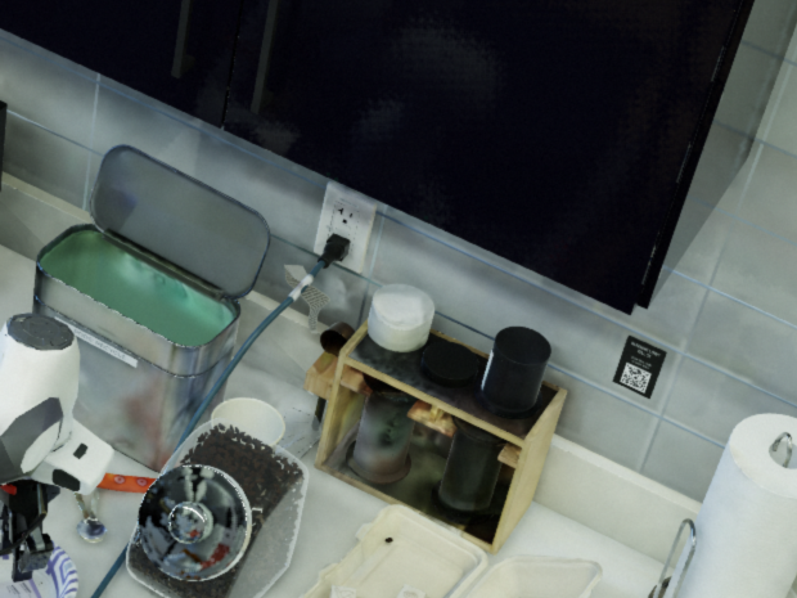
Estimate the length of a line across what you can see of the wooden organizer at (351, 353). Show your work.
True span ~ 31.5 cm
Opposite edges: (307, 370), (539, 477)
Span in the image = sqrt((539 - 307)**2 + (477 - 370)**2) = 255 px
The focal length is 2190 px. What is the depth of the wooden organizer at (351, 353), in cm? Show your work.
Distance = focal length * true span / span in the image = 2190 * 31.5 / 255 = 270.5 cm
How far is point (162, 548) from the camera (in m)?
2.44
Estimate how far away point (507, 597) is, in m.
2.66
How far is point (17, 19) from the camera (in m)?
2.26
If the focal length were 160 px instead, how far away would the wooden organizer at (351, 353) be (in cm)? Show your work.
Distance = focal length * true span / span in the image = 160 * 31.5 / 255 = 19.8 cm
